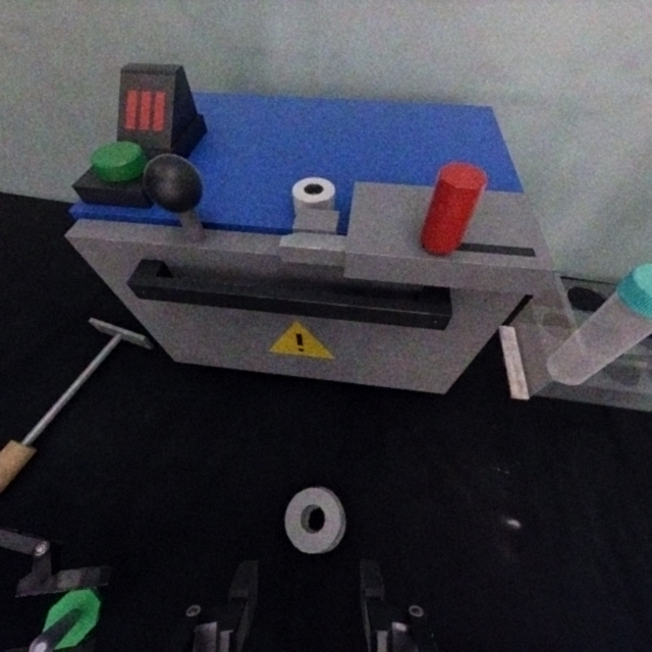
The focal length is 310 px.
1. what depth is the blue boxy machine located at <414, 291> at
About 15.1 cm
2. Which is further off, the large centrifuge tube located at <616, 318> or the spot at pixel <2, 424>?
The spot at pixel <2, 424>
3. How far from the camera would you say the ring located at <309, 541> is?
About 19.5 cm
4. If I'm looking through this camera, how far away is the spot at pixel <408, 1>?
About 21.4 cm
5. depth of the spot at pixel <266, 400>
About 27.2 cm
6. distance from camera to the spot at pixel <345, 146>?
About 19.1 cm
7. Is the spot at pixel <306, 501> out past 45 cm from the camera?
No
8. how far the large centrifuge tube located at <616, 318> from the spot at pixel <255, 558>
About 28.0 cm
